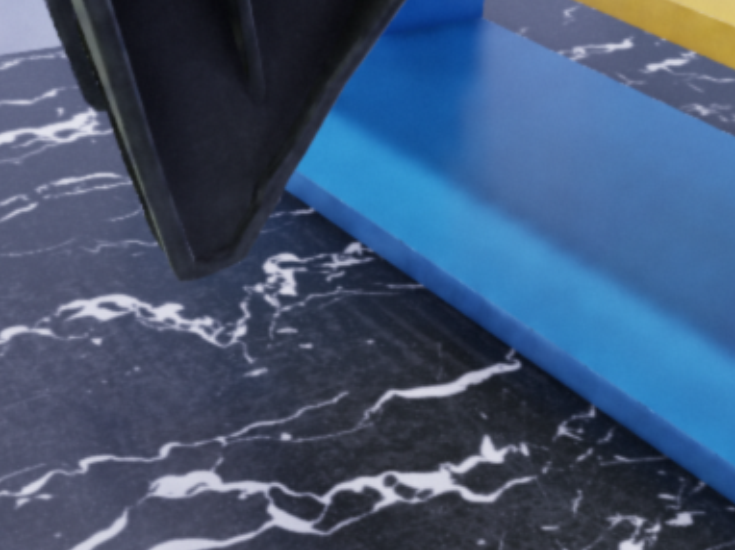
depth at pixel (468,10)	77.7 cm
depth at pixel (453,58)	72.6 cm
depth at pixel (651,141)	65.1 cm
